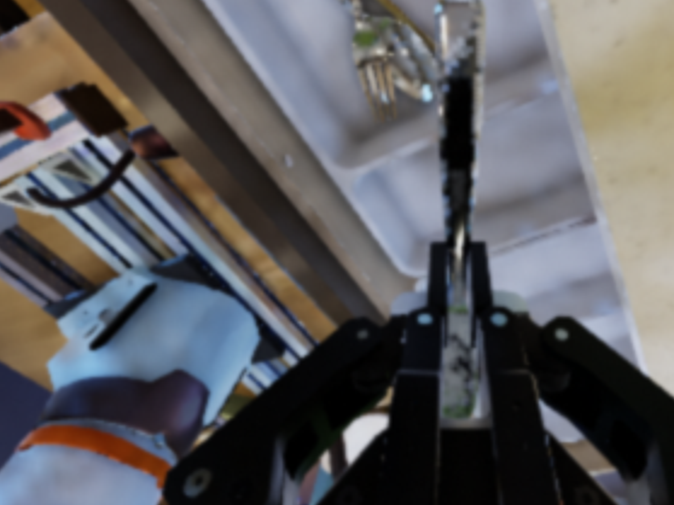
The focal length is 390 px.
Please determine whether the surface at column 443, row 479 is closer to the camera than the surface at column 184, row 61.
Yes.
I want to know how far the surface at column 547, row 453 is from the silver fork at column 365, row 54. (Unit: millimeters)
286 millimeters.
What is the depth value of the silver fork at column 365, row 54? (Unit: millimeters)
286 millimeters.
